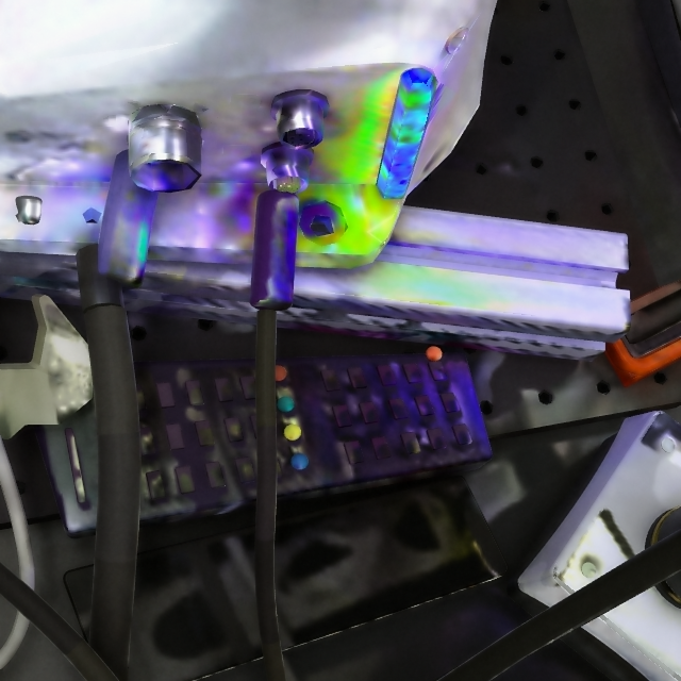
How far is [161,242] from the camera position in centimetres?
37.3

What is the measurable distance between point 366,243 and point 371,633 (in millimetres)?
146

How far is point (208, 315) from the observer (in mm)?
423

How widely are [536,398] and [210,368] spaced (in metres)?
0.132

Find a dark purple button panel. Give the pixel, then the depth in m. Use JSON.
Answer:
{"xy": [374, 426], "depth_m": 0.411}

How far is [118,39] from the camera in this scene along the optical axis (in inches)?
12.36

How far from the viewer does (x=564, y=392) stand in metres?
0.451

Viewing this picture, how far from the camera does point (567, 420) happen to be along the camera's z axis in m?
0.447

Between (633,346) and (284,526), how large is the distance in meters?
0.157

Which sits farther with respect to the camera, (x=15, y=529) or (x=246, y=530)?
(x=246, y=530)

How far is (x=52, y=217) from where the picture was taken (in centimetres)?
36.9

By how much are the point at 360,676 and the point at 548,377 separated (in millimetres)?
138

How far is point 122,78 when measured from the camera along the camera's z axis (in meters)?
0.321

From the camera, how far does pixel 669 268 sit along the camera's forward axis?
1.618 ft

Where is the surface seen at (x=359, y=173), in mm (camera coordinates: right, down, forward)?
(6, -57, 382)

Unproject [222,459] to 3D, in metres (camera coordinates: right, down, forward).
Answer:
(-0.041, 0.042, 0.397)

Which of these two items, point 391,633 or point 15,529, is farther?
point 391,633

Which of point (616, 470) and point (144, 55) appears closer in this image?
point (144, 55)
